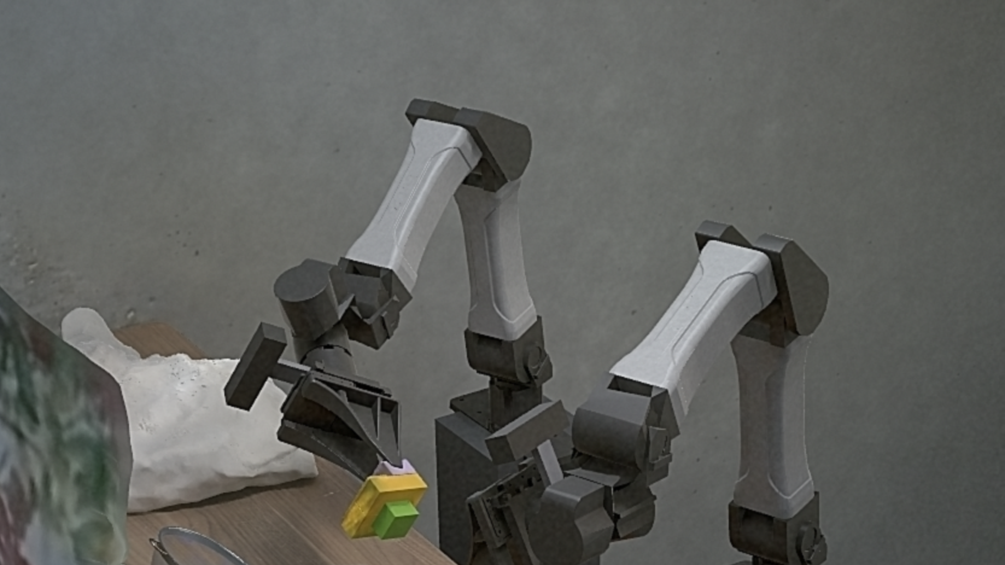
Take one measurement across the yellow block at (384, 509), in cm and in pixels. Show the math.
True span ≈ 6.3 cm
Opposite edges: (384, 474), (384, 539)
Span in pixels = 539 - 474 = 65 px
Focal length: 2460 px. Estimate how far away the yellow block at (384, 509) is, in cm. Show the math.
Distance = focal length * true span / span in pixels = 2460 * 6.3 / 65 = 238.4 cm
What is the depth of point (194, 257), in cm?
317.2
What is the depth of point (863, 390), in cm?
383.2
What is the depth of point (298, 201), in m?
3.21
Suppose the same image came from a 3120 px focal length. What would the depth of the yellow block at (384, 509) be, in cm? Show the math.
Distance = focal length * true span / span in pixels = 3120 * 6.3 / 65 = 302.4 cm
